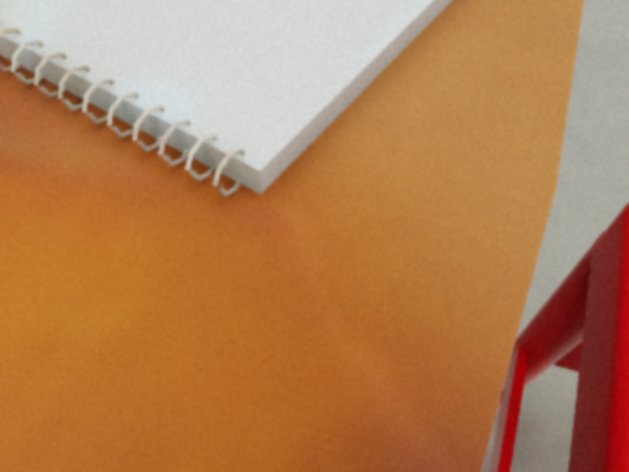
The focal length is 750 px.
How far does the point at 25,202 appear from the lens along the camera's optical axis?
227mm

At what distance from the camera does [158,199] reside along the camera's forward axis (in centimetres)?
22.9

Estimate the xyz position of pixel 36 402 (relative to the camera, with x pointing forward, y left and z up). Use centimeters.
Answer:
(18.6, 6.8, -4.1)

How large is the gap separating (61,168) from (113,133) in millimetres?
21

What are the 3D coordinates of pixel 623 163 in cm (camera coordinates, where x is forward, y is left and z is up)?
(119.6, -50.4, 11.8)

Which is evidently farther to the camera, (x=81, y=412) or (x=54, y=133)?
(x=54, y=133)

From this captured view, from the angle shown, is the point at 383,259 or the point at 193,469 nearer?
the point at 193,469

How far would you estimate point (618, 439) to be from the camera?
414mm

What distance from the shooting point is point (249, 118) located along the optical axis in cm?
23.7

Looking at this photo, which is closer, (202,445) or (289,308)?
(202,445)

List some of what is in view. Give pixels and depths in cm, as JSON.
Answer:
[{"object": "white spiral notebook", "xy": [284, 57], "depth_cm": 25.7}]

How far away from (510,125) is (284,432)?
0.136m

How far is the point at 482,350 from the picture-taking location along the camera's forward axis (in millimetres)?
199

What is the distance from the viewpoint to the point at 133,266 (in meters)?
0.213

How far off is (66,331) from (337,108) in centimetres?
11.3

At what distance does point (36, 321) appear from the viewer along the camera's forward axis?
0.658ft

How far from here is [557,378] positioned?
94.3cm

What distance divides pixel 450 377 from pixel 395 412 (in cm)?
1.8
